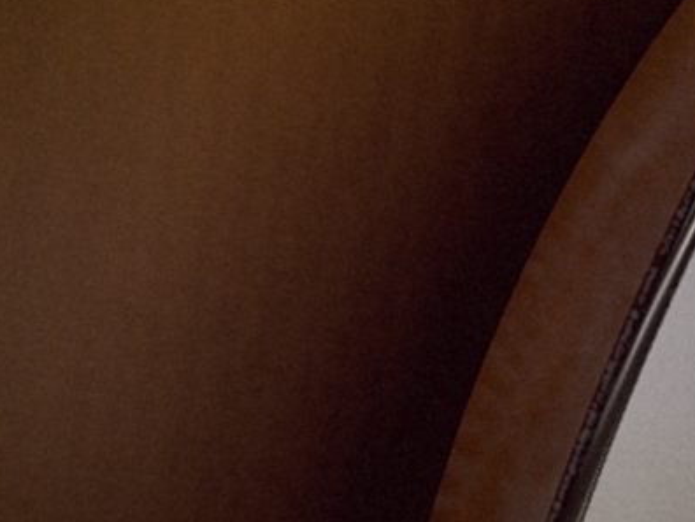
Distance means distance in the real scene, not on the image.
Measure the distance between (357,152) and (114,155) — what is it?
2.1 centimetres

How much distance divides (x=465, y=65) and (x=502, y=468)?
3.7 centimetres

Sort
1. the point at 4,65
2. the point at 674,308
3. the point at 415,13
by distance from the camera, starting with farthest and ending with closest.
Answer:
1. the point at 674,308
2. the point at 415,13
3. the point at 4,65

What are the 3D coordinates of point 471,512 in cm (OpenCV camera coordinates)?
(0.8, 1.6, 7.4)

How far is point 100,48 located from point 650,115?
1.38 inches

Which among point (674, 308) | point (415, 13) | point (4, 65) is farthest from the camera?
point (674, 308)

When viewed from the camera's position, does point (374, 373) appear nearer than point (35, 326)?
No

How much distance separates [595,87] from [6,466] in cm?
6.2

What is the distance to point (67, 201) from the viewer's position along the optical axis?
7.4 cm

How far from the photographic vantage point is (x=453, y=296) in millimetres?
103

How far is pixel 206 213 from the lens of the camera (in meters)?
0.08

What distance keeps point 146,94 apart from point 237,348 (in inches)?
0.85

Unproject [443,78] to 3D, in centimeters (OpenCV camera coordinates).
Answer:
(0.8, -1.5, 9.3)

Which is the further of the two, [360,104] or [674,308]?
[674,308]

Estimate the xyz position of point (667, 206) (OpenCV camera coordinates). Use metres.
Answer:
(0.018, -0.003, 0.066)

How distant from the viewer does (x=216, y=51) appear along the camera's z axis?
78 millimetres

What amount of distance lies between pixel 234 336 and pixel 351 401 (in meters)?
0.01

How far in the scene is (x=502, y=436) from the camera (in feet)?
0.24

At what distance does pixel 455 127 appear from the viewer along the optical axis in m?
0.10

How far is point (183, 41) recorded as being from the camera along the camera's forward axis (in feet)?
0.25

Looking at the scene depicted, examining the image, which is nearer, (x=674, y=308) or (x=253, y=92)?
(x=253, y=92)

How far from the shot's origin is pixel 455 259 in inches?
3.99

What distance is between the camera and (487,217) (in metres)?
0.10
